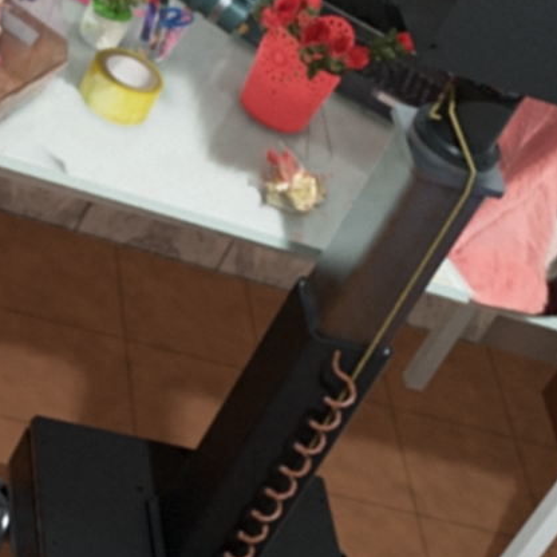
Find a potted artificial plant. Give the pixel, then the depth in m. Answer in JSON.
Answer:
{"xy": [110, 27], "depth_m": 3.344}

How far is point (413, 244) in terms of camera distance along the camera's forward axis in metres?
2.953

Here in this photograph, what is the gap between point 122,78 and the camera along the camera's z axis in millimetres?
3298

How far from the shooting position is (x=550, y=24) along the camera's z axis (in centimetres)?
270.4

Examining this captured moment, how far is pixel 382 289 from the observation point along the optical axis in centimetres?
300.3

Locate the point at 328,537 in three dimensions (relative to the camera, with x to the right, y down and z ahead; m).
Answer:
(0.085, 0.441, 3.576)

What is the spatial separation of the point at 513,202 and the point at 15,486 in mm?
946

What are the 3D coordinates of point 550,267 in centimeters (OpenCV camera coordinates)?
(43.6, -1.8, 334.5)

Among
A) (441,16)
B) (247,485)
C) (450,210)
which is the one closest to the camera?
(441,16)

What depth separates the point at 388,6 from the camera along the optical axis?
3.758 metres

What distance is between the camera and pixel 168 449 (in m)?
3.561

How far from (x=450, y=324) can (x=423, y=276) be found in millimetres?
1383

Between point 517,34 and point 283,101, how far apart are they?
743 millimetres

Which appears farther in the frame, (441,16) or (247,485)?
(247,485)

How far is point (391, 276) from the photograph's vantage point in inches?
117.65

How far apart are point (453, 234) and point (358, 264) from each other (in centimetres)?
14.2

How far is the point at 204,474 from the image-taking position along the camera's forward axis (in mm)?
3282

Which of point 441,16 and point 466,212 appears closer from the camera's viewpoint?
point 441,16
